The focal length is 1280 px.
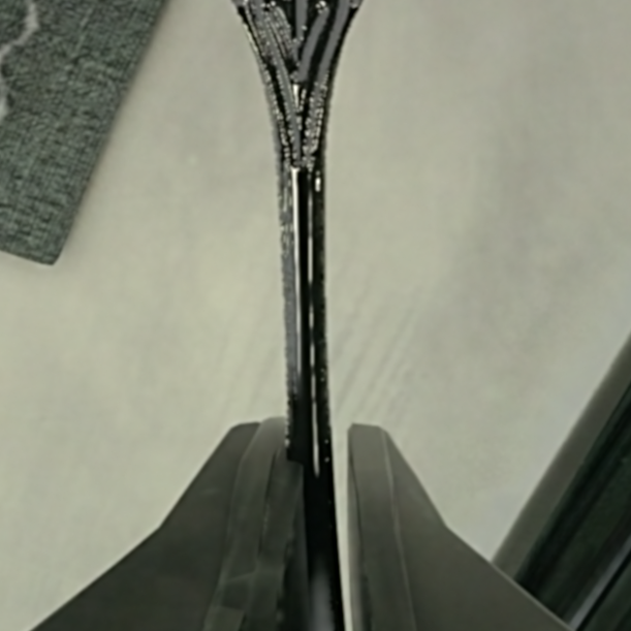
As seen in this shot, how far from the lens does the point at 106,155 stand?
0.807 feet

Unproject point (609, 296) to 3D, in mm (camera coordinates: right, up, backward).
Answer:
(61, 4, -263)

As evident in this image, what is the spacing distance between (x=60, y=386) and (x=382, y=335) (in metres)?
0.069

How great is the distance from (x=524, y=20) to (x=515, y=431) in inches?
3.73

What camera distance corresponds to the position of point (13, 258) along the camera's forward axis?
0.258m

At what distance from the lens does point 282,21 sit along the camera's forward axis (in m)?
0.111

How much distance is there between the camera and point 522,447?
0.284 m

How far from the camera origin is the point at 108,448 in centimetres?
28.4

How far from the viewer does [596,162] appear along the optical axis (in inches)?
9.71

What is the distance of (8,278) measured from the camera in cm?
26.0

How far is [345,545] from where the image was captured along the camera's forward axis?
300 millimetres

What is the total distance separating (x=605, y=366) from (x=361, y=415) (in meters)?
0.054

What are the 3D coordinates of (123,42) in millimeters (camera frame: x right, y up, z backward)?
(-33, 48, -228)

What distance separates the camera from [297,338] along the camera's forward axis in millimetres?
121

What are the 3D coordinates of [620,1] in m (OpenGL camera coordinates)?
(0.055, 0.057, -0.229)

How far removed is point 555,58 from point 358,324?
6.9cm
